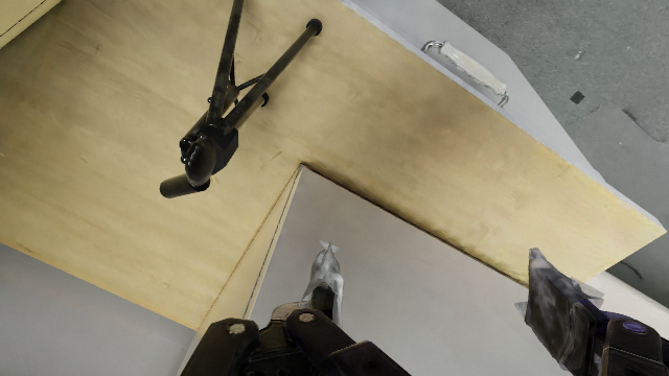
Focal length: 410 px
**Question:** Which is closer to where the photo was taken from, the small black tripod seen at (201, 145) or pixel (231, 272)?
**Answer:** Going with the small black tripod seen at (201, 145).

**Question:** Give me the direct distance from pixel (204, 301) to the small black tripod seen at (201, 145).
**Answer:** I'd say 532mm.

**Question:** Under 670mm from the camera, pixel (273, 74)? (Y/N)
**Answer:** Y.

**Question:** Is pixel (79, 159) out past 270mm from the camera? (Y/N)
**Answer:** Y.

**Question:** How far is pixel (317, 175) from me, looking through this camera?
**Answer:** Roughly 476mm.

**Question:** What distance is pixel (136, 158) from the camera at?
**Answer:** That's 557mm.

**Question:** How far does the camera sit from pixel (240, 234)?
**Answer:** Depth: 616mm.

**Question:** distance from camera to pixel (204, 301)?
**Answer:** Close to 722mm.

